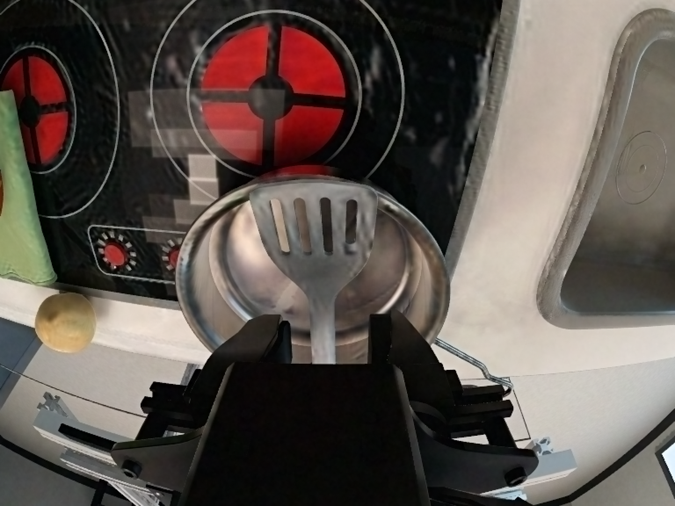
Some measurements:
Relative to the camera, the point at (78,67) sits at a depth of 3.8 in.
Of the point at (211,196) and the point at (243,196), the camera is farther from the point at (211,196).
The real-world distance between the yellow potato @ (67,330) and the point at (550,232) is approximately 9.6 in.
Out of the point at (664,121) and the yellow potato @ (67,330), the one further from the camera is the point at (664,121).
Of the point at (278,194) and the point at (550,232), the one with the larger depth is the point at (550,232).
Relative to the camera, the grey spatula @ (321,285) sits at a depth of 4.7 in.
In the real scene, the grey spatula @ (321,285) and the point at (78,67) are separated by 5.1 in, point to point.
